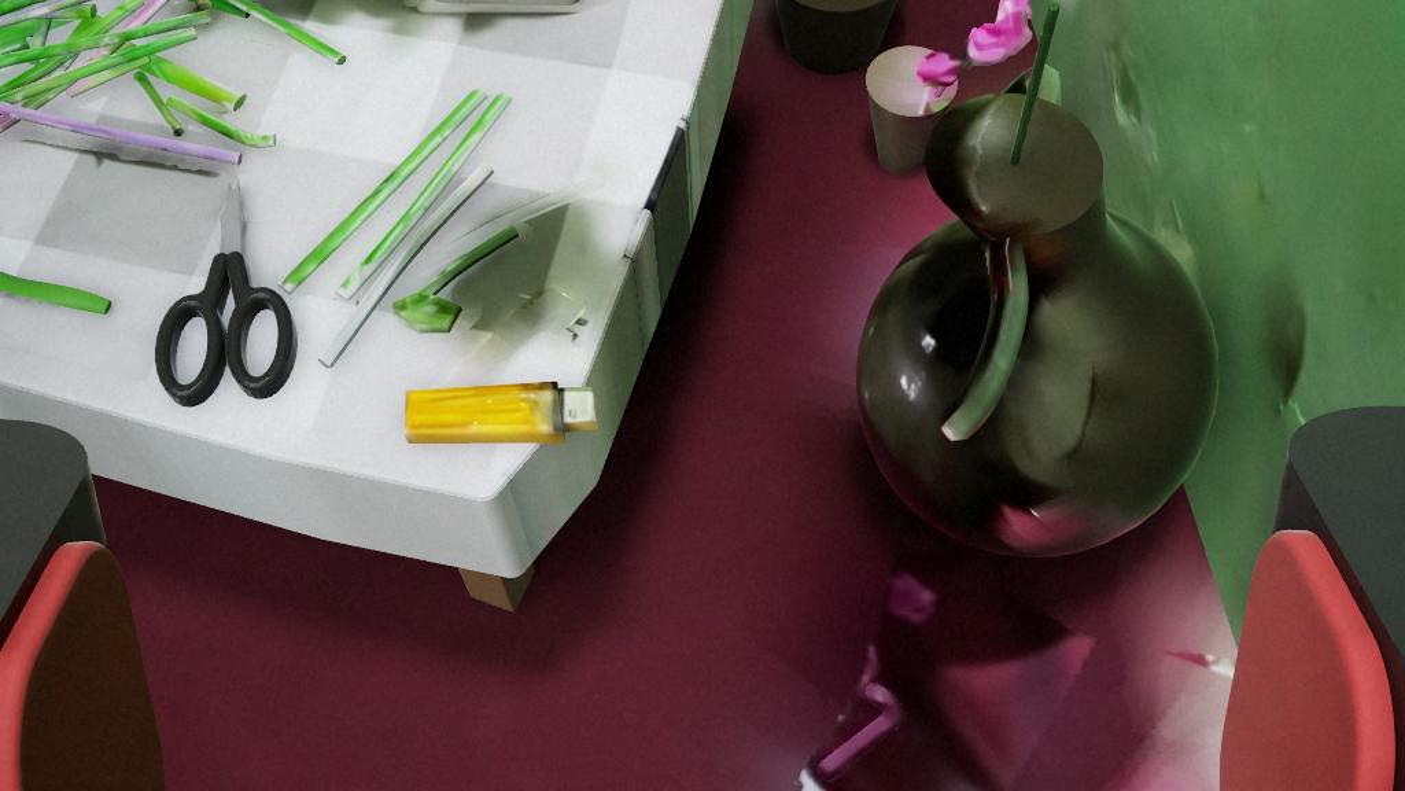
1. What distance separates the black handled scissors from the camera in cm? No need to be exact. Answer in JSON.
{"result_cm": 64}
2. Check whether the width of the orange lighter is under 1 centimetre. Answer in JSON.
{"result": false}
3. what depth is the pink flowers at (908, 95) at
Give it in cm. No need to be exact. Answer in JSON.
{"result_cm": 94}
